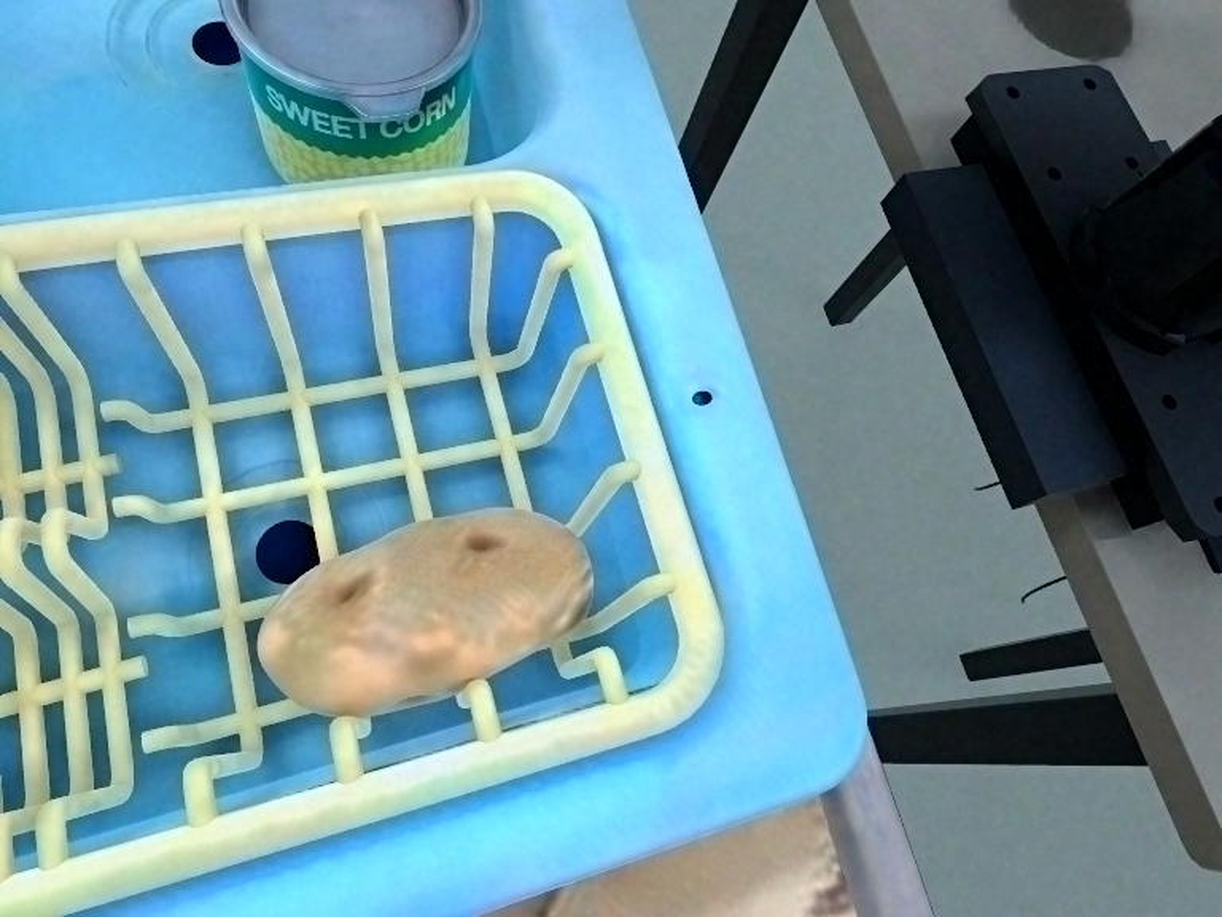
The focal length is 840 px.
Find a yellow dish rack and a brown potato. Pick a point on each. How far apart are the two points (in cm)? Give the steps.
Yellow dish rack: at (287, 218), depth: about 18.1 cm
Brown potato: at (502, 608), depth: about 16.5 cm
Difference in the image plane: about 9.4 cm
Depth difference = 18.1 - 16.5 = 1.6 cm
Distance = sqrt(difference in the image plane^2 + depth difference^2) = sqrt(9.4^2 + 1.6^2) = 9.5 cm
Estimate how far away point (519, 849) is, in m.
0.155
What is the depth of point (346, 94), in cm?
20.7
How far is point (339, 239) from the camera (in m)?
0.198
